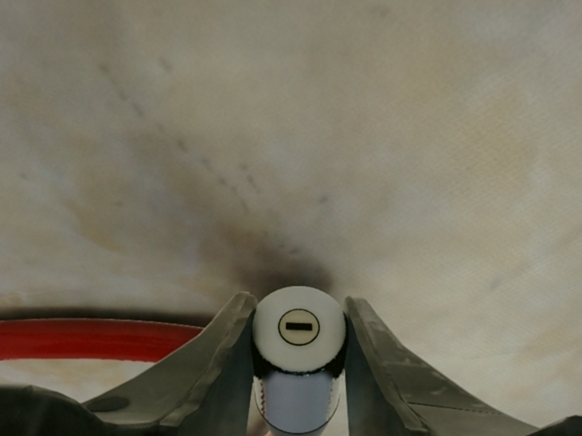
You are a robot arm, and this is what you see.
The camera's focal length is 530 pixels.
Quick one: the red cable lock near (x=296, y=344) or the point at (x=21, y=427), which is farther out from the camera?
the red cable lock near (x=296, y=344)
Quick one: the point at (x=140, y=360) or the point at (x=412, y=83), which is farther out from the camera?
the point at (x=140, y=360)
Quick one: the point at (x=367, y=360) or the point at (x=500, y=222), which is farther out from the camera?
the point at (x=500, y=222)
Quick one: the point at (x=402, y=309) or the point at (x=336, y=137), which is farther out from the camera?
the point at (x=402, y=309)
